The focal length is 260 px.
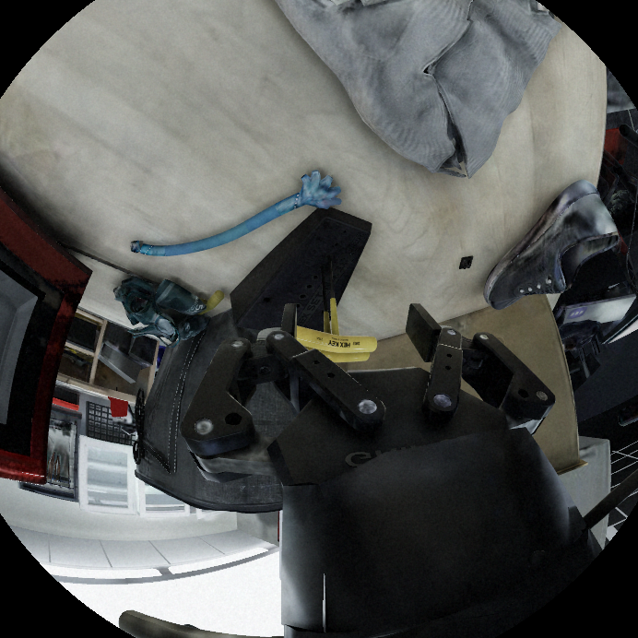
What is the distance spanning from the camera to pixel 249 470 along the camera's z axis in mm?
71

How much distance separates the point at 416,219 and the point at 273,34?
0.684 feet

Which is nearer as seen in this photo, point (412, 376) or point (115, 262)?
point (412, 376)

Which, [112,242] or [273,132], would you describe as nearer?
[273,132]

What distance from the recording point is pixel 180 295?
12.45 inches

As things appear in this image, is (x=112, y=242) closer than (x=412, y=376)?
No

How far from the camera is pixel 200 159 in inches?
6.51

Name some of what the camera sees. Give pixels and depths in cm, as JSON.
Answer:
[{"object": "grey cloth", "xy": [425, 55], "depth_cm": 7.5}, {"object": "grey sneaker", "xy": [571, 232], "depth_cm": 17.0}, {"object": "hex key", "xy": [336, 339], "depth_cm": 20.9}, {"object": "long thin blue tube", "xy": [319, 193], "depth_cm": 19.2}, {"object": "crumpled dark teal fabric", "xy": [148, 302], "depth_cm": 28.9}]

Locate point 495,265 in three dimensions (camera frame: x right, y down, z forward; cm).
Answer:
(25.0, -7.3, 30.3)

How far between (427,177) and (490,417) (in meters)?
0.198

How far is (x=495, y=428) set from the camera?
6.8cm

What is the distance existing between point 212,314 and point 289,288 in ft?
0.632

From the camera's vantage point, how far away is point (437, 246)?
0.273m

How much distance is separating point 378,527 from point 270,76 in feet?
0.681

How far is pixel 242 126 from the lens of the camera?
145 millimetres

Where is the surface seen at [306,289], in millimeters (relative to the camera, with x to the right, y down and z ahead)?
(-14, -34, 291)

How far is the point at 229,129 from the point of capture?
145 millimetres

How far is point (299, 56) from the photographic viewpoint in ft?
0.330
